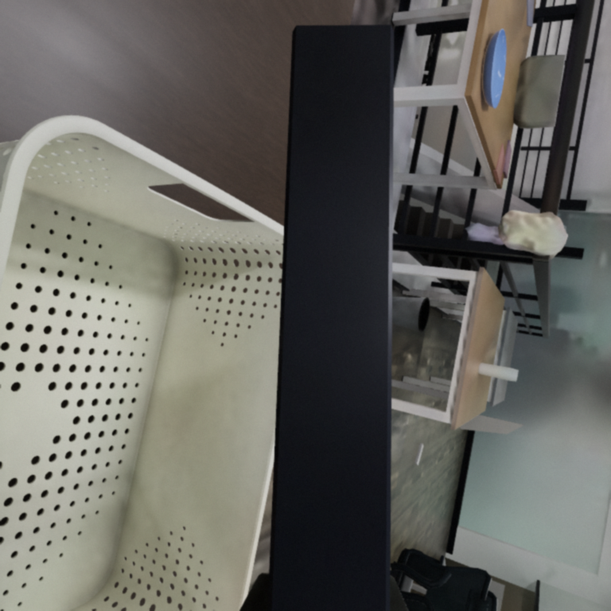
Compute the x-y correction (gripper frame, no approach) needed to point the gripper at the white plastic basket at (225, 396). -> Left by 9.2 cm and down by 15.3 cm.
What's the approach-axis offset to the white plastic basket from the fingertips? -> Approximately 28.9 cm.
